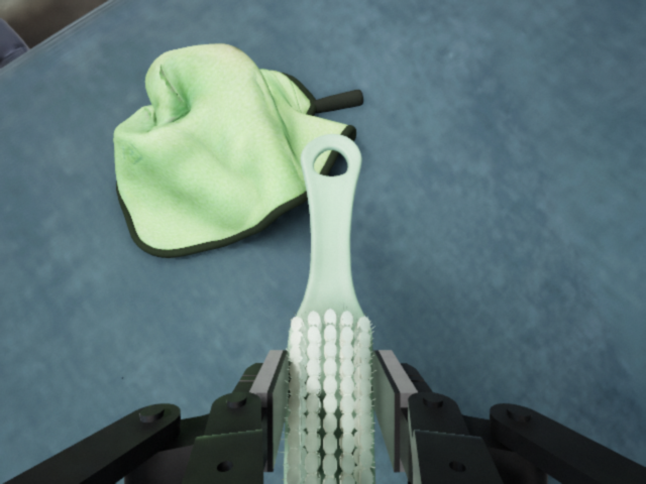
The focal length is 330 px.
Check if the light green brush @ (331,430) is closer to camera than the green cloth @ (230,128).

yes

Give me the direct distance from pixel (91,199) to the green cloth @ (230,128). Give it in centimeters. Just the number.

16.4

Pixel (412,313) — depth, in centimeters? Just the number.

25.8

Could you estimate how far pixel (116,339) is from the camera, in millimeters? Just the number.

263

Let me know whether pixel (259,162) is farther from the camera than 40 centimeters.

no

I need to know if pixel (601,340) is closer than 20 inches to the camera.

yes

